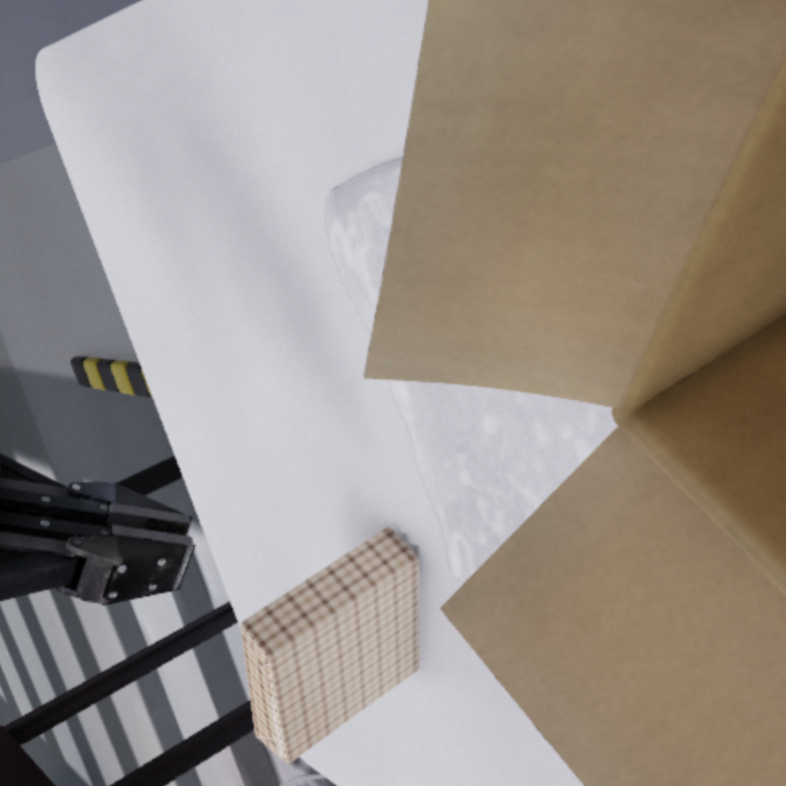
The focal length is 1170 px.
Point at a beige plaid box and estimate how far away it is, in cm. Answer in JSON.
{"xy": [360, 645], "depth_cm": 64.8}
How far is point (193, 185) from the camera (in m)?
0.69
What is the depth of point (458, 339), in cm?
27.2
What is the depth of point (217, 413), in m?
0.81
